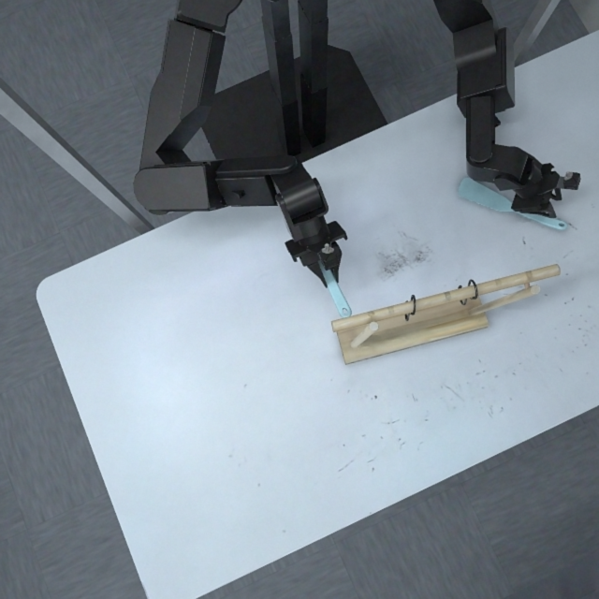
Could you check if the light blue spatula at (486, 194) is closer to the camera than 5.1 feet?
Yes.
How far is the wooden hanging rack at (376, 337) from me, looking through this camera?
Its depth is about 3.9 feet.
If you stretched a string from the light blue spatula at (486, 194) straight to the wooden hanging rack at (376, 337), how long would it be?
Approximately 1.4 feet.
Quick one: depth of pixel (372, 439)?
Depth: 3.8 feet.
How far off is pixel (311, 279) from pixel (220, 296)?
Estimated: 0.7 feet.
Need depth of pixel (461, 208) from the camera.
I'd estimate 4.1 feet.
